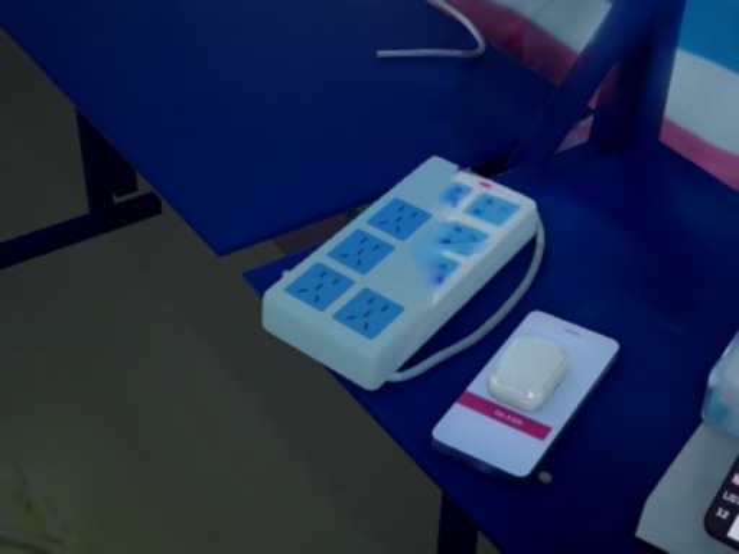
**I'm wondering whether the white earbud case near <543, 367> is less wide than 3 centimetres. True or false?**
false

